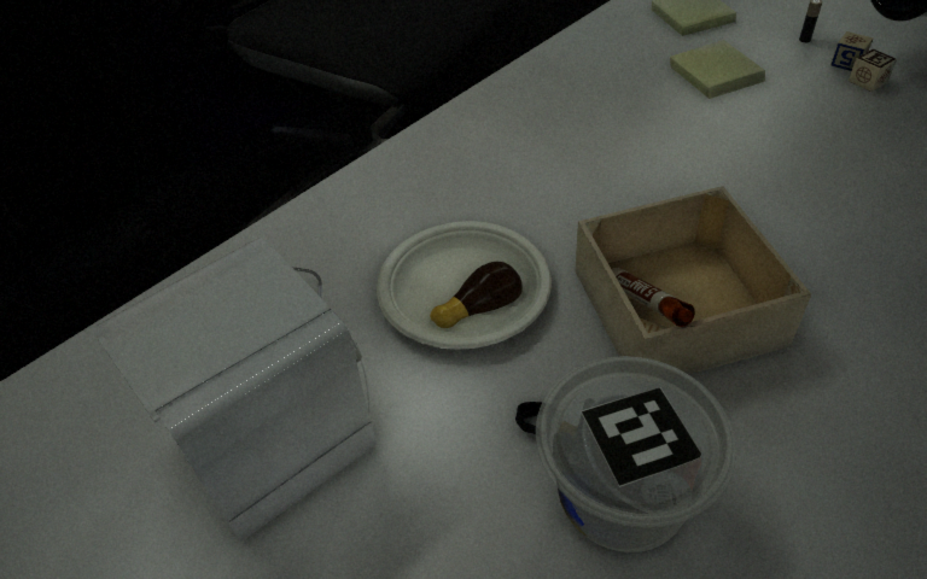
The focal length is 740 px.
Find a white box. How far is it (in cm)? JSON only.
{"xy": [275, 432], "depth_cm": 46.6}
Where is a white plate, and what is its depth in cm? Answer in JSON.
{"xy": [414, 264], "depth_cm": 67.8}
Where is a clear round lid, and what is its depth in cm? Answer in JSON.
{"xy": [657, 461], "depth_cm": 44.9}
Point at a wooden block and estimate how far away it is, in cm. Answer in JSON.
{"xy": [869, 69], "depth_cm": 80.6}
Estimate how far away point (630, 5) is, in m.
0.985
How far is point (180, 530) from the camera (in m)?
0.520
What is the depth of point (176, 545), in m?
0.512
